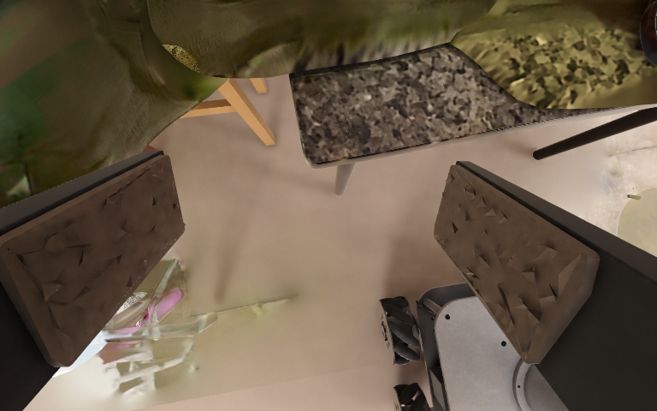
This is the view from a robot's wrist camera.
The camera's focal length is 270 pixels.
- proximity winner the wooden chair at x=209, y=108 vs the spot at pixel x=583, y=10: spot at pixel x=583, y=10
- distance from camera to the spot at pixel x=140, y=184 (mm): 62
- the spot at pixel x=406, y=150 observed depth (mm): 233
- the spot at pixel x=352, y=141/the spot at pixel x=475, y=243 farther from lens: spot at pixel x=352, y=141
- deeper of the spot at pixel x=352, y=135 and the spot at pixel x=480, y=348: spot at pixel x=480, y=348
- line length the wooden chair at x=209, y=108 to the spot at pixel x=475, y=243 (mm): 747
